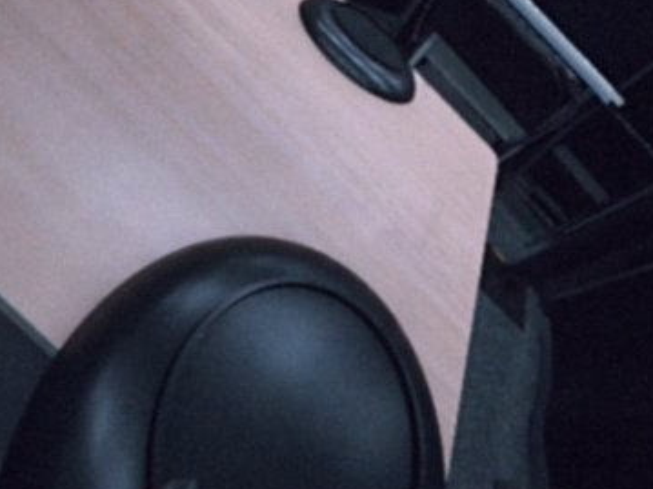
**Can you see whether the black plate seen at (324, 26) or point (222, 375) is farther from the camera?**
the black plate seen at (324, 26)

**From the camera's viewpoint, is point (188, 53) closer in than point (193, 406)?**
no

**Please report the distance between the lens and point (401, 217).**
334 millimeters

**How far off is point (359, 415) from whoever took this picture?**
191 millimeters

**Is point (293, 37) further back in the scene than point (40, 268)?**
yes

